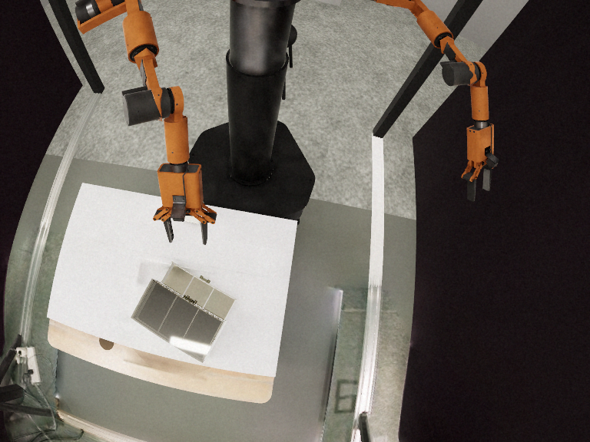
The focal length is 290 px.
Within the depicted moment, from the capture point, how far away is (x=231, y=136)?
0.90m

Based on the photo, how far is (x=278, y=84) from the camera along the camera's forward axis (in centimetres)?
67.1

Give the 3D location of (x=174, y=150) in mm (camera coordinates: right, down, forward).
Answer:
(-215, -125, 476)

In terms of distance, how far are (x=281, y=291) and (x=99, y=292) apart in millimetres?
585

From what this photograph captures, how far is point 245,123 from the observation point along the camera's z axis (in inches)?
30.86

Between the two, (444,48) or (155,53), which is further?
(444,48)

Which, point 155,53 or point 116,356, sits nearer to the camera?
point 155,53

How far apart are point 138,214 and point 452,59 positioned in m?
1.00

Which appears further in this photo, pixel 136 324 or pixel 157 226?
pixel 157 226

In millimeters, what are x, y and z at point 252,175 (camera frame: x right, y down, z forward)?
(-164, -175, 1096)

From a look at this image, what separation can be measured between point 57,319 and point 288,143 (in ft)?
3.77

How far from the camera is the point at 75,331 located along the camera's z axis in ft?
2.33

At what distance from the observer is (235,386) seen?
759mm

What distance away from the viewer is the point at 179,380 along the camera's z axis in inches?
28.93

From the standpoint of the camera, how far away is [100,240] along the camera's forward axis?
80.1 cm

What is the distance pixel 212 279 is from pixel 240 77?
569mm

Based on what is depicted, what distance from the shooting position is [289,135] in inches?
49.52
